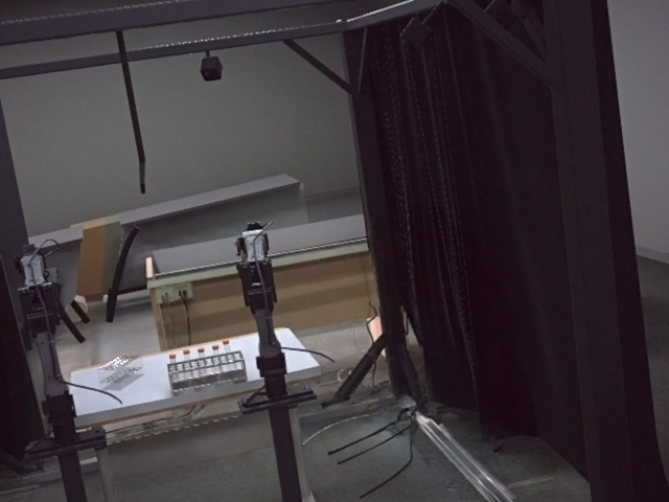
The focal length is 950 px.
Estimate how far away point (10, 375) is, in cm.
439.6
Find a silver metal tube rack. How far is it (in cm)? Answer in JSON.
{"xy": [229, 378], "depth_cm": 305.5}
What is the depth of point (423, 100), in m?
3.659
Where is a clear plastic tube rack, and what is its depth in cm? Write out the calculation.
Pixel: (108, 382)
Edges: (99, 386), (142, 360)
Span in the image = √((142 - 99)² + (386 - 360)²) = 50 px
Real span ≈ 17.6 cm
Distance = focal length · real span / span in the image = 950 · 17.6 / 50 = 334.4 cm
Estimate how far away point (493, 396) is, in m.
3.702
